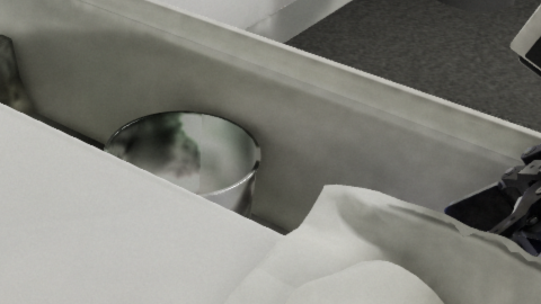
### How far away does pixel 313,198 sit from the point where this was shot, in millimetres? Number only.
597

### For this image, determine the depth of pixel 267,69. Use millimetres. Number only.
568

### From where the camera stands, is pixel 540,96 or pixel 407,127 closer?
pixel 407,127

